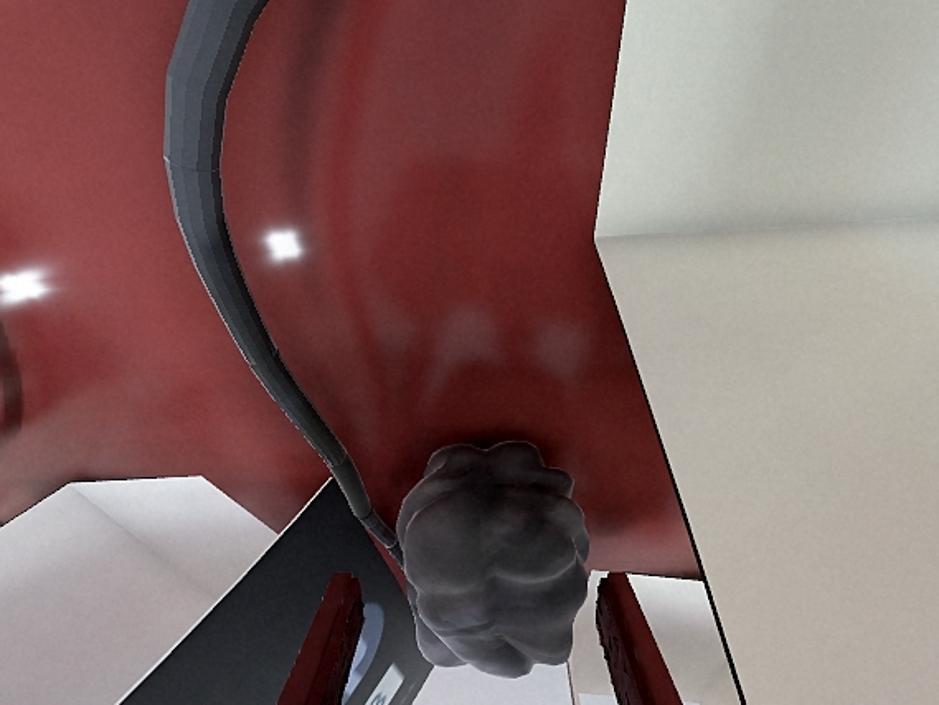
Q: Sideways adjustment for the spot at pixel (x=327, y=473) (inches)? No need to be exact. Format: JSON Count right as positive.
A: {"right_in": -2}
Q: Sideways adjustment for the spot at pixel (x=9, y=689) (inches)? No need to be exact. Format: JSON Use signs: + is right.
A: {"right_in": -7}
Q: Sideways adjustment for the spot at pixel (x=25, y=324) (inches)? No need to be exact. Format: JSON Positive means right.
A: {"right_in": -4}
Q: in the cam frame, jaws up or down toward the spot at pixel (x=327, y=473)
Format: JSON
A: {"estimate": "up"}
